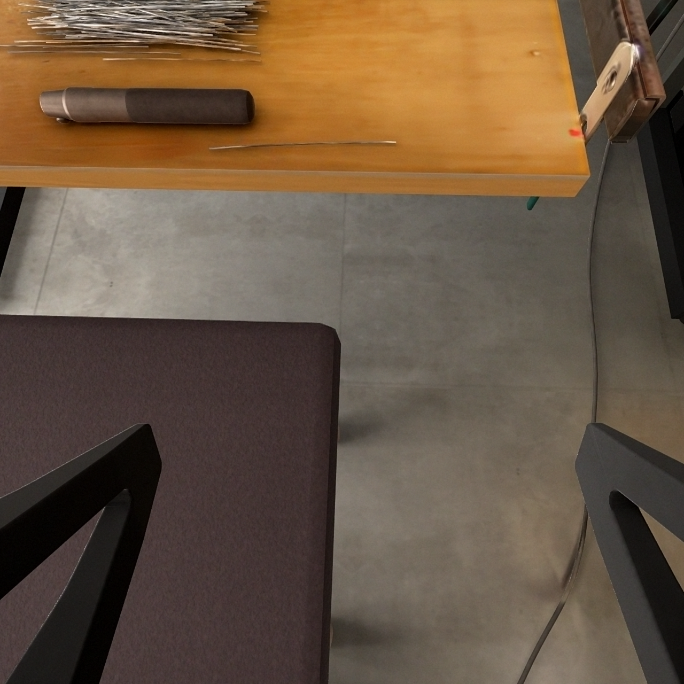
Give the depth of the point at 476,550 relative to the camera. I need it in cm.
That's 78.1 centimeters.

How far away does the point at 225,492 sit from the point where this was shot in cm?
Looks like 33.9 centimeters.

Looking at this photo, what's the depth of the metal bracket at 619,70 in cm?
Maybe 17.6 centimeters.

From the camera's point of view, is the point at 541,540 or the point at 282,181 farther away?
The more distant is the point at 541,540.

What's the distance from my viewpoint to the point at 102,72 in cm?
22.0 centimeters or so.

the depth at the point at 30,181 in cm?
Looks like 21.4 centimeters.

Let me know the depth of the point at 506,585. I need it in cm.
It's about 76.4 centimeters away.

